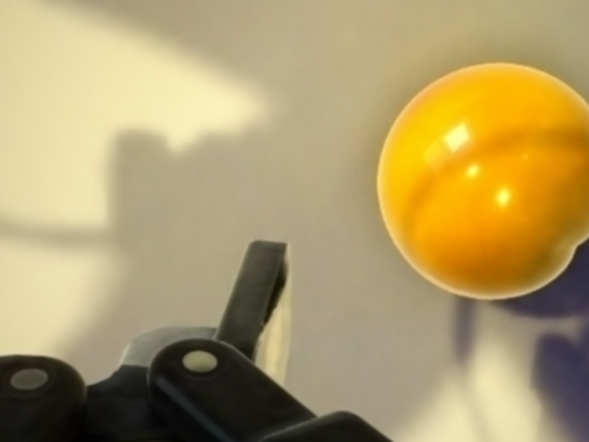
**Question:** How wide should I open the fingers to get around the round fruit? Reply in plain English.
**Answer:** The round fruit measures 2.2 inches across.

